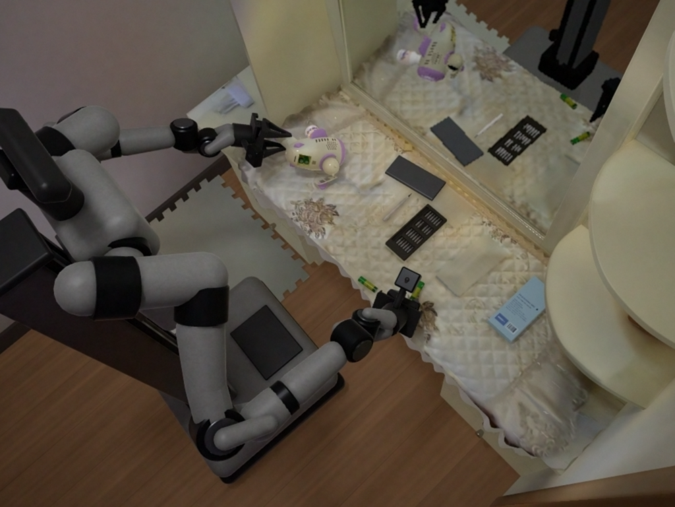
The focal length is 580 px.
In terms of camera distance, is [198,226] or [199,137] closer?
[199,137]

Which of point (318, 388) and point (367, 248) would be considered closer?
point (318, 388)

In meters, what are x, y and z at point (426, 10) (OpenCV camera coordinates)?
(0.165, -0.450, 1.086)

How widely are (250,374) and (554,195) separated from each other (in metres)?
1.072

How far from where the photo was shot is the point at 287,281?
2.125m

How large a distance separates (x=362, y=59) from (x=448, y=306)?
0.627 m

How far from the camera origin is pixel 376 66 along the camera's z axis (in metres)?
1.383

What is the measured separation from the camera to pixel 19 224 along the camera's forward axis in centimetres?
89.7

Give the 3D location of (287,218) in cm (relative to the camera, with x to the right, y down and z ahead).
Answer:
(-13.1, -9.1, 153.6)

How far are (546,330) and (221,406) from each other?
725 mm

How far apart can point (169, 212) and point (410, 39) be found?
4.433 ft

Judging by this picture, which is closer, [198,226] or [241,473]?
[241,473]

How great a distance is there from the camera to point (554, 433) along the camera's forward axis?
1.189 m

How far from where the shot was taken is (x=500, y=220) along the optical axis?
4.566ft

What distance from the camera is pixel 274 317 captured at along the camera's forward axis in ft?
6.154

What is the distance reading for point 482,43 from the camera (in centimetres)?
102.6

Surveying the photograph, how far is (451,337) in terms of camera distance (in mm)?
1294
